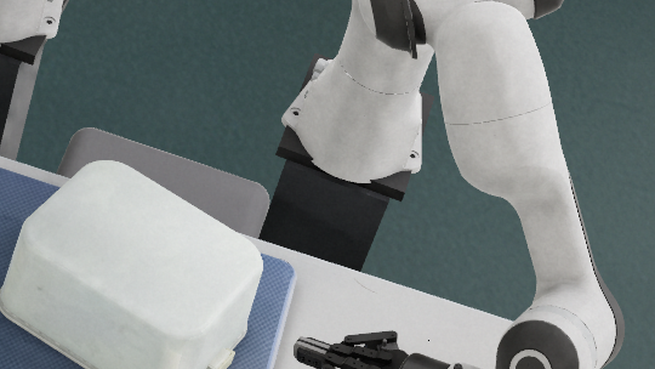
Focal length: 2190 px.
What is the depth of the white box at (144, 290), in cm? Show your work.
Physical size ~ 28.0 cm
Opposite edges: (26, 218), (235, 346)
Size in pixels = sqrt((235 - 26)**2 + (346 - 218)**2) = 245 px
Depth = focal length * physical size / size in pixels = 2190 * 28.0 / 245 = 250.3 cm
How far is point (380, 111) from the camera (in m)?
2.702
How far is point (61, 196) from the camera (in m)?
2.431
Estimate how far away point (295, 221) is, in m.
2.823
